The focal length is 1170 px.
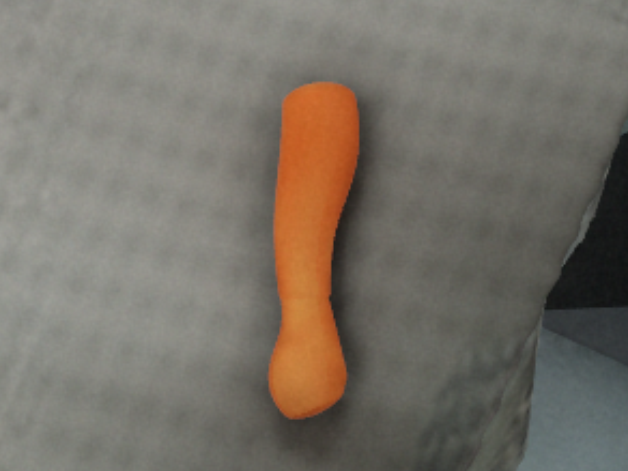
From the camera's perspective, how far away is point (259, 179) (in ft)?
0.845

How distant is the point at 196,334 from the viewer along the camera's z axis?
0.836 ft

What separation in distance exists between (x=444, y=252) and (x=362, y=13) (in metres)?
0.056

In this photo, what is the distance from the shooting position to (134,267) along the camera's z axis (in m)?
0.256

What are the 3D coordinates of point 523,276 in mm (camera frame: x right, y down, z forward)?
(46, 9, 256)

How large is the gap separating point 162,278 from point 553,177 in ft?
0.291

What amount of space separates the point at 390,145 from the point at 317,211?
0.089ft

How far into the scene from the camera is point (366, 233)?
257 millimetres

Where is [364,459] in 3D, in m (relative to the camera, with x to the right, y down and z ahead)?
(0.011, 0.049, 0.253)

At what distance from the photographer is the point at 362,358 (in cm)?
25.5

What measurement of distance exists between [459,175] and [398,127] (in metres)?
0.017

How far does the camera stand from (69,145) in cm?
25.8

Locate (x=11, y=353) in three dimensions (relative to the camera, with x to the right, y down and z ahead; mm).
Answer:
(-66, 26, 254)

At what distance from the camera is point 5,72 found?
25.9cm

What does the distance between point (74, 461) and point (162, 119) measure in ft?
0.254

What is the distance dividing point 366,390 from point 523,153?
6.2 cm

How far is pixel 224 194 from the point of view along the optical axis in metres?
0.257

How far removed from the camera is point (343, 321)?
0.838 ft
